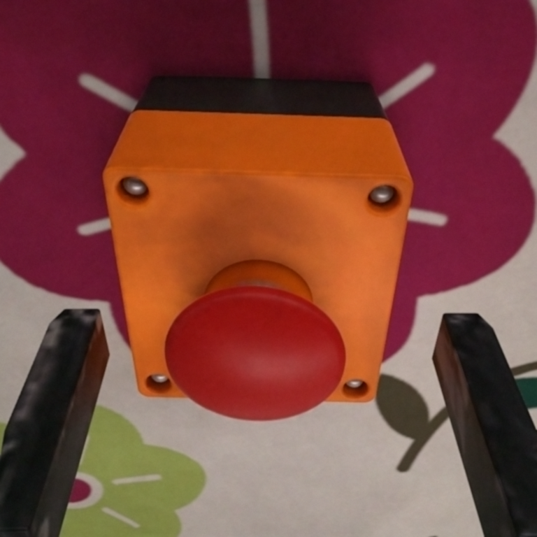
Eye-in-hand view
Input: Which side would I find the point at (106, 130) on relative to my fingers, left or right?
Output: left
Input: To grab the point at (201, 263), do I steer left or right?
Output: left
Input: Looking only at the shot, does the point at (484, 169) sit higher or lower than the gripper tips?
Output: higher
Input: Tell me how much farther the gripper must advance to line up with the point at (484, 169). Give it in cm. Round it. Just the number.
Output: 7
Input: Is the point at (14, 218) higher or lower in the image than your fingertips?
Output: higher
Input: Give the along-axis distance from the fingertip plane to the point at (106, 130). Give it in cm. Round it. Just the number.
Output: 7
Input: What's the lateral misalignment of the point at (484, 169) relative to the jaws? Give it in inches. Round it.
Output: 3 right
